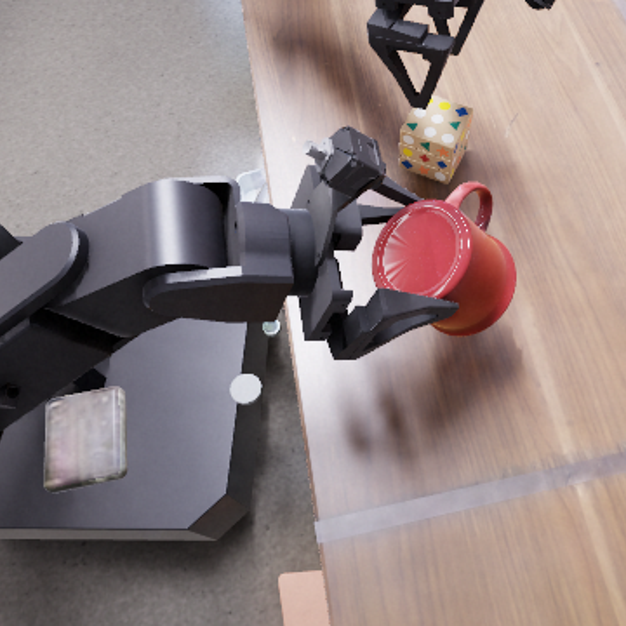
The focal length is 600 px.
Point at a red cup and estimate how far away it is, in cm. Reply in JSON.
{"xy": [442, 268], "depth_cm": 40.9}
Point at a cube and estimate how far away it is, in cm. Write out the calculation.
Pixel: (440, 138)
Edges: (420, 173), (447, 101)
Apparent size = sqrt((447 - 420)**2 + (173 - 101)**2) = 77 px
Actual size ~ 7.6 cm
Distance = focal length * actual size / apparent size = 600 * 7.6 / 77 = 59.2 cm
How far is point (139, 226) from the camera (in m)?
0.33
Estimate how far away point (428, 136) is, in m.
0.58
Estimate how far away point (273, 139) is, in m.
0.65
